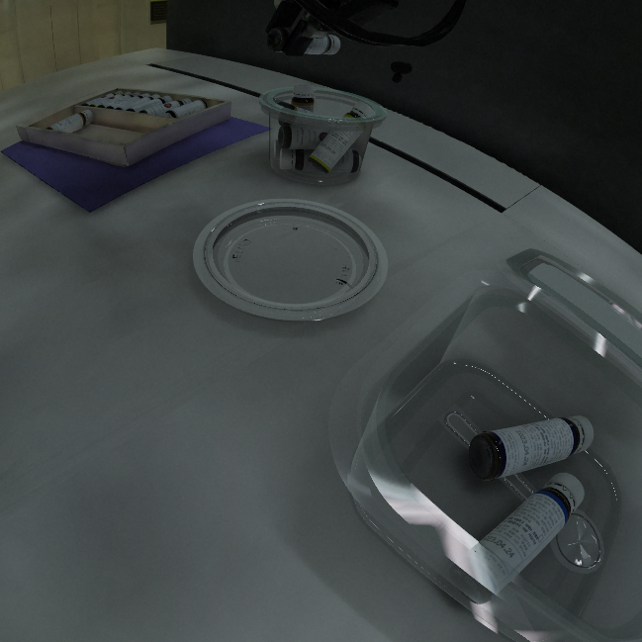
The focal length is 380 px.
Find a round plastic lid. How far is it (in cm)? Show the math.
Position in the image: (331, 273)
Edge pixels: (192, 261), (387, 261)
Span in pixels = 387 - 192 = 195 px
Actual span ≈ 13.2 cm
Depth = focal length · actual span / span in pixels = 380 · 13.2 / 195 = 25.7 cm
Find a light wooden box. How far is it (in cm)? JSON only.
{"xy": [122, 134], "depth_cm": 39.0}
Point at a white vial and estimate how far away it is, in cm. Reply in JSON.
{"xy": [488, 465], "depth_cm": 16.5}
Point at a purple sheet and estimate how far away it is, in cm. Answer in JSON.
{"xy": [112, 183], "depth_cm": 30.8}
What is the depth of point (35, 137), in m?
0.359
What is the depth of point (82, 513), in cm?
13.5
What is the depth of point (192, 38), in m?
0.841
